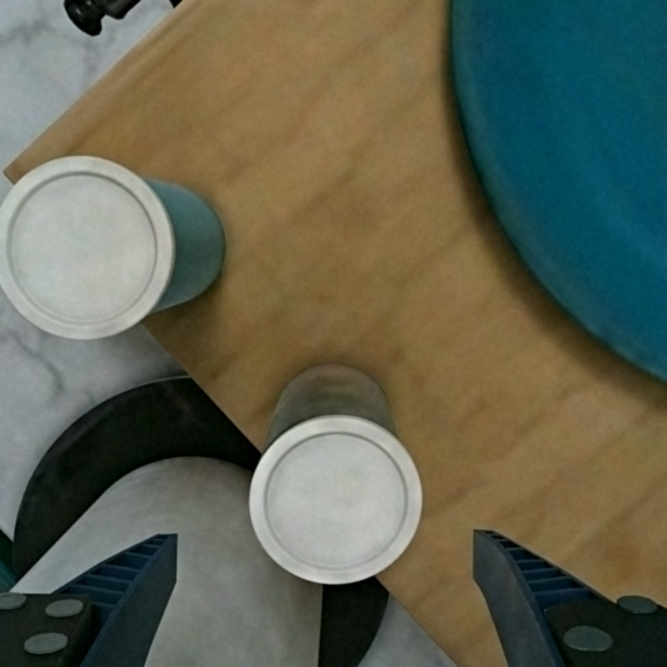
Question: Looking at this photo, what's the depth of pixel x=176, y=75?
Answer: 26.2 centimeters

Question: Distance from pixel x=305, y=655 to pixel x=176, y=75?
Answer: 21.7 centimeters

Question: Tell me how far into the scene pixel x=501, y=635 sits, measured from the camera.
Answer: 13.7 centimeters

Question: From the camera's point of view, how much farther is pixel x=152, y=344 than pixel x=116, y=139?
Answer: 14.9 centimeters

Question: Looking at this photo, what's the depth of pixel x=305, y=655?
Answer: 30.3 centimeters

